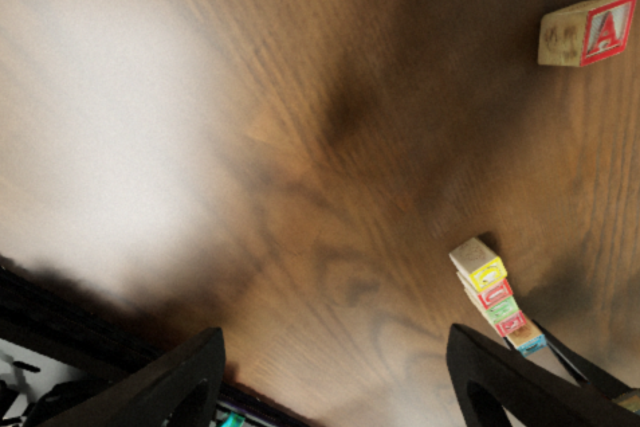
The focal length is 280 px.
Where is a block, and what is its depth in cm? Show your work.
Position in the image: (471, 255)
Edge pixels: (463, 274), (494, 252)
Apparent size = √((494 − 463)² + (274 − 252)²) = 38 px
Actual size ≈ 3.2 cm
Distance = focal length × actual size ÷ apparent size = 280 × 3.2 ÷ 38 = 23.6 cm
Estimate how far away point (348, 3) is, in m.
0.155
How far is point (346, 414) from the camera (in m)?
0.369
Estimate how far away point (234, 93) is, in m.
0.166
